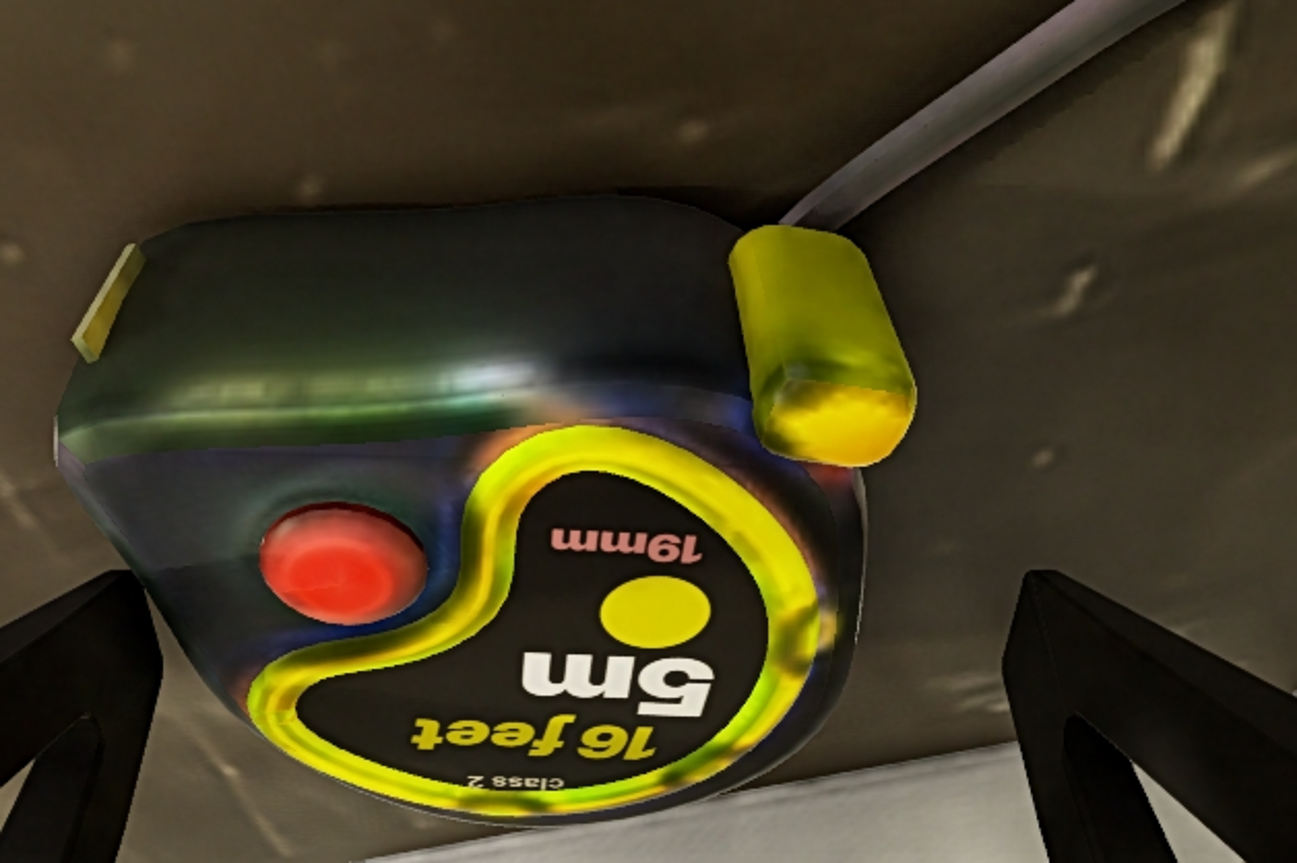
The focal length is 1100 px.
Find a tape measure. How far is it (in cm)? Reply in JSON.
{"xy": [494, 603], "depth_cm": 10.3}
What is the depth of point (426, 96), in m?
0.108
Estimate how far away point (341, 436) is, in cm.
9.2
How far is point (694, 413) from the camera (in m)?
0.091
